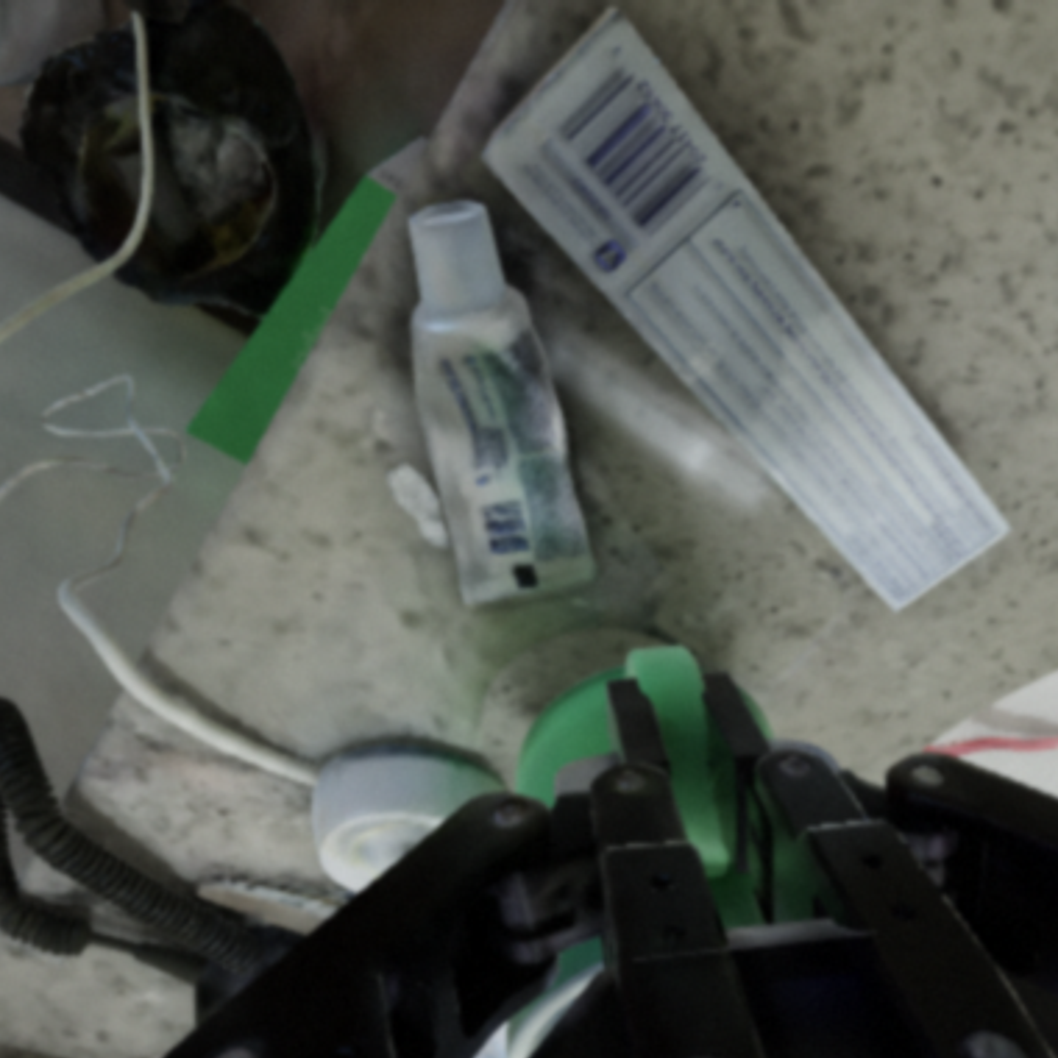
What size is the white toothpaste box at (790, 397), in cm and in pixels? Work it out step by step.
Physical size ≈ 14.1 cm
Endpoints: (545, 77), (933, 584)
Size in pixels = √((933 - 545)² + (584 - 77)²) = 638 px
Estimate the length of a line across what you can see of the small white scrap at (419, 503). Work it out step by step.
Physical size ≈ 2.5 cm
Endpoints: (396, 468), (447, 545)
Size in pixels = √((447 - 396)² + (545 - 468)²) = 92 px
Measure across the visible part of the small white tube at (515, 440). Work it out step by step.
Physical size ≈ 3.3 cm
Endpoints: (432, 459), (564, 430)
Size in pixels = √((564 - 432)² + (459 - 430)²) = 135 px
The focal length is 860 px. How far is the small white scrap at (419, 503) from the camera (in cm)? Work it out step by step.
Distance = focal length × physical size / size in pixels = 860 × 2.5 / 92 = 23.4 cm
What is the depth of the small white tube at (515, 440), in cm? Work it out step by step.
Distance = focal length × physical size / size in pixels = 860 × 3.3 / 135 = 21.0 cm
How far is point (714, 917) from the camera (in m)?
0.094
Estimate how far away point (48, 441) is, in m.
0.625
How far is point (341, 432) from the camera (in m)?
0.213
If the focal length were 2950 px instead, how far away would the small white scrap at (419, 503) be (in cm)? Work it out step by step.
Distance = focal length × physical size / size in pixels = 2950 × 2.5 / 92 = 80.2 cm
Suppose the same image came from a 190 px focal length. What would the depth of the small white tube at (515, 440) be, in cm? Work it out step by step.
Distance = focal length × physical size / size in pixels = 190 × 3.3 / 135 = 4.6 cm
